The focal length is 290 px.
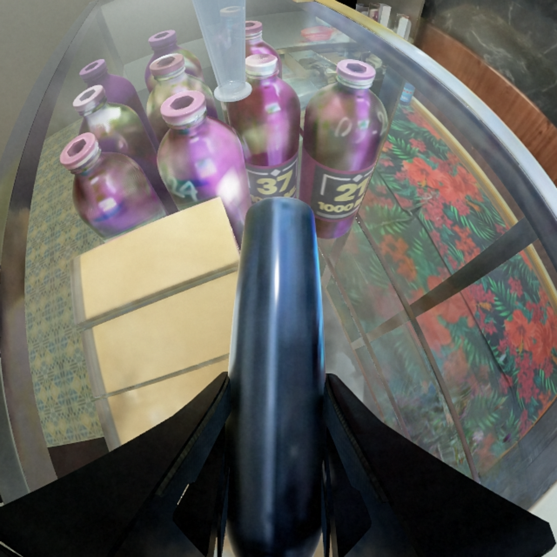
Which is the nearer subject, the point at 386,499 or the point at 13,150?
the point at 386,499

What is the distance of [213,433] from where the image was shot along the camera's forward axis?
2.42 inches

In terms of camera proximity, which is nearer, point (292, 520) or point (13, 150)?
point (292, 520)

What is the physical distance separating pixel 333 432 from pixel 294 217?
7.1 cm

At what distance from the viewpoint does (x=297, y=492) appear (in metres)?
0.065

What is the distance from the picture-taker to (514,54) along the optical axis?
0.715 m

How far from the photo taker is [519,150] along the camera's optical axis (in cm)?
15.7

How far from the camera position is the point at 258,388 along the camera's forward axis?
0.078 metres

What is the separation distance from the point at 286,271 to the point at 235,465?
0.062m

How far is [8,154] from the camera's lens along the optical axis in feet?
0.560

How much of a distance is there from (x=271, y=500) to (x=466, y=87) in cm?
32.1

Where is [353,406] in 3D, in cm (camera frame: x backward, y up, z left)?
(-6.7, -3.3, -1.9)

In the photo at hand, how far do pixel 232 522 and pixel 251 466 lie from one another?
0.072 ft

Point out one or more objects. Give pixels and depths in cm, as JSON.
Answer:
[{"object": "clear measuring cylinder", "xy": [223, 19], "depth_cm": 10.9}, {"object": "dark blue handheld mixer", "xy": [271, 263], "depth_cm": 9.3}]

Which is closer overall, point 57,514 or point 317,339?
point 57,514

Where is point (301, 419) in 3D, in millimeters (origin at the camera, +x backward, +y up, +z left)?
(-74, -40, -6)

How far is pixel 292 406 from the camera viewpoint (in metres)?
0.075

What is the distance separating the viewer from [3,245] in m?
0.134
